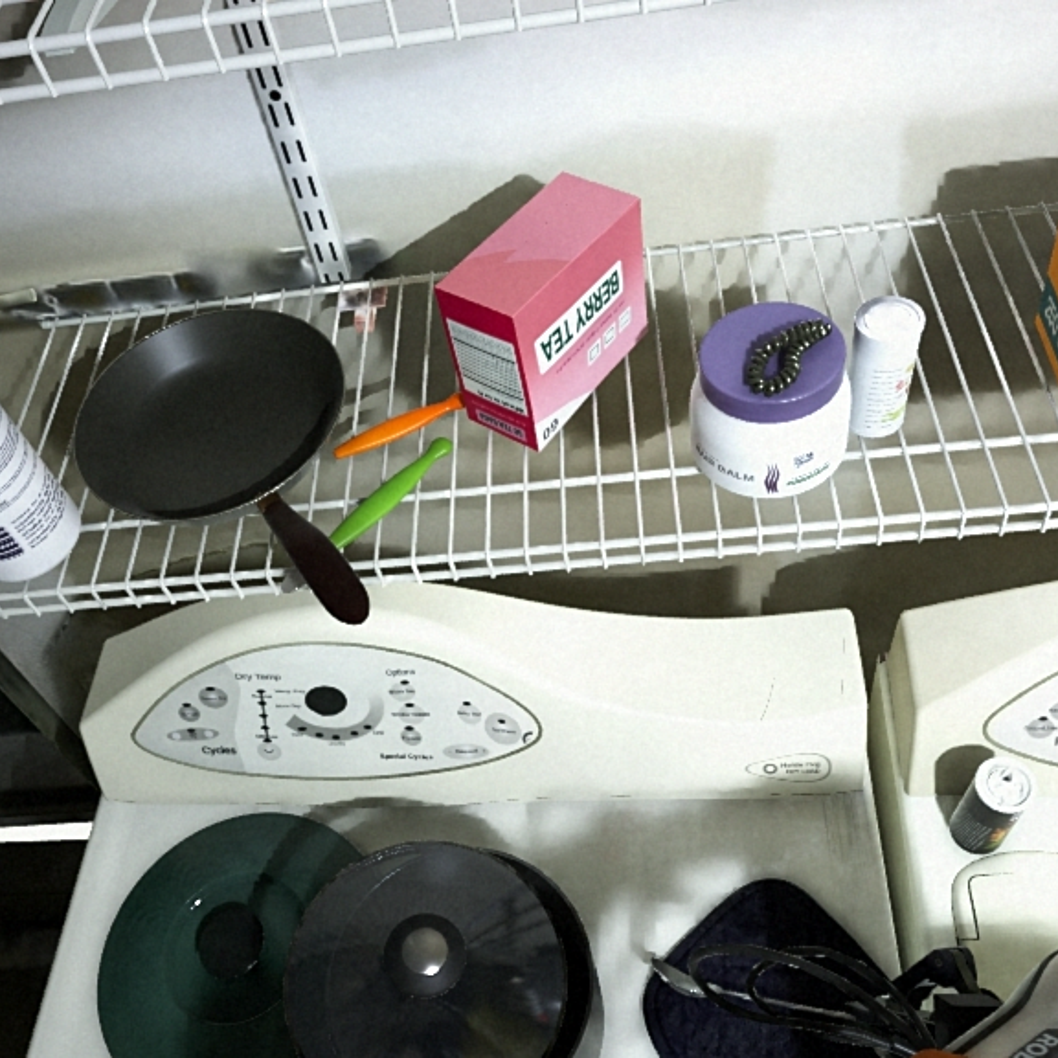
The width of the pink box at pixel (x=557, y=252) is 0.179 metres.
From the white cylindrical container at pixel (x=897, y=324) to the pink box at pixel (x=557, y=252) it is 0.217 metres.
